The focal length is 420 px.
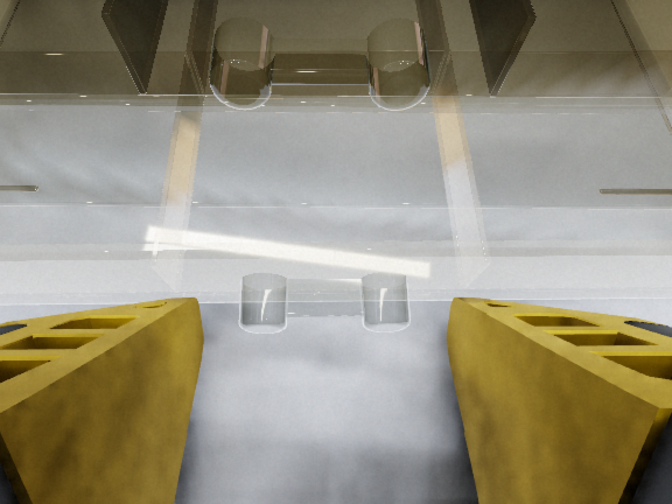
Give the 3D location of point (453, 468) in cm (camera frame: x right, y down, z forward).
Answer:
(2.5, 4.6, 9.0)

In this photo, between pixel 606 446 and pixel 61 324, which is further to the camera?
pixel 61 324

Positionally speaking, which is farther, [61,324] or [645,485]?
[61,324]

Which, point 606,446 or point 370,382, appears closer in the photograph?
point 606,446

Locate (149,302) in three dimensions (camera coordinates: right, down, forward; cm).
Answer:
(-3.9, 1.1, 8.5)

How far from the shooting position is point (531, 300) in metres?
0.108

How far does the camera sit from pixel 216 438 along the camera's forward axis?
91 mm

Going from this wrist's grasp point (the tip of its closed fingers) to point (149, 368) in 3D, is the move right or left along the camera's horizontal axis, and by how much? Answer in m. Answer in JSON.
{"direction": "left", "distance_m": 0.028}

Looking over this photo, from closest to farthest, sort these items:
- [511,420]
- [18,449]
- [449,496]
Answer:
[18,449] < [511,420] < [449,496]

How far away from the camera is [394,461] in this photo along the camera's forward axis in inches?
3.55

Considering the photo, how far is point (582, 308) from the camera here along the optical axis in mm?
107

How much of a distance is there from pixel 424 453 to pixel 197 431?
0.050 metres

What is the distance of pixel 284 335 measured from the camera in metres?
0.101

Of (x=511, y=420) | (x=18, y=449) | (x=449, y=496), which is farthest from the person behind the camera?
(x=449, y=496)

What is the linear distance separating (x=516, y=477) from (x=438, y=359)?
0.038 meters

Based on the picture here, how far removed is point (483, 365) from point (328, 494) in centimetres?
4.2

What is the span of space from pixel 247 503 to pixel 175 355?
35 mm

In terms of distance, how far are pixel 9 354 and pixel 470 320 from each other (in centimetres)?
7.6

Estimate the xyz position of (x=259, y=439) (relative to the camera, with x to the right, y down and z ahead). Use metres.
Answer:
(-0.017, 0.041, 0.091)

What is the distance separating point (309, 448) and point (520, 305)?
54mm

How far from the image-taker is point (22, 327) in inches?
2.54

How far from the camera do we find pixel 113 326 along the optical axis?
74 millimetres

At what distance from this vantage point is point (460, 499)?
8.8 centimetres

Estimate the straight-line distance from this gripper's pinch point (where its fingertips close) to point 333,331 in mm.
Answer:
6

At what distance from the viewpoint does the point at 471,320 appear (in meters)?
0.084

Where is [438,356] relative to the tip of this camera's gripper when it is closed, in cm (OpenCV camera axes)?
(2.7, 1.0, 0.2)
